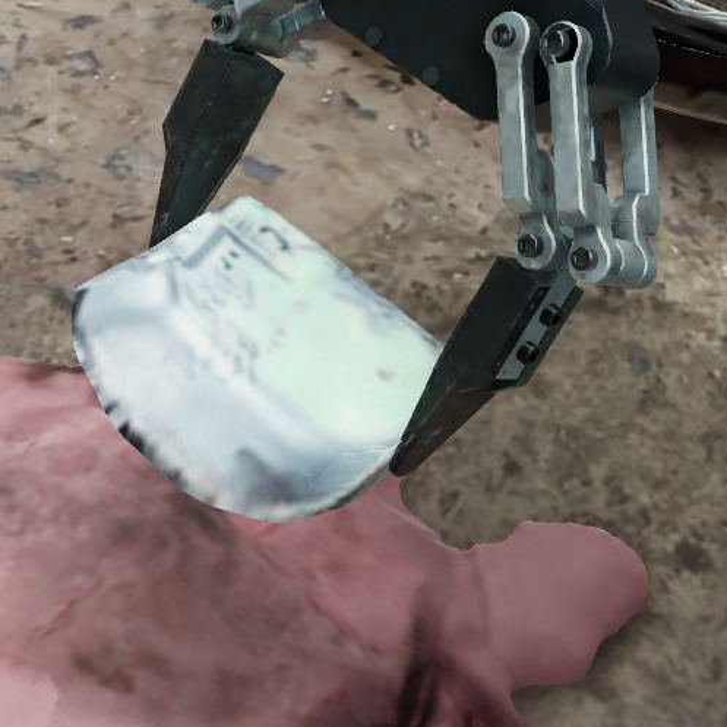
Prompt: What's the spatial distance between the silvery cover located at (300, 340) and the spot at pixel (299, 606)?
A) 9 centimeters
B) 15 centimeters
Response: A

Prompt: Does the gap between the lens and the silvery cover located at (300, 340) exceed 58 centimeters?
A) Yes
B) No
Response: B

Prompt: the depth at the spot at pixel (291, 236)?
A) 15 centimeters
B) 25 centimeters
C) 9 centimeters
D) 42 centimeters
Response: D

Prompt: How far back is the spot at pixel (278, 559) relative to the spot at pixel (204, 375), as seen by the camera?
A) 7 centimeters
B) 4 centimeters
Response: A

Prompt: What's the distance from my viewpoint to the spot at pixel (543, 117)?
A) 54 centimeters
B) 123 centimeters
C) 82 centimeters
D) 36 centimeters
Response: D

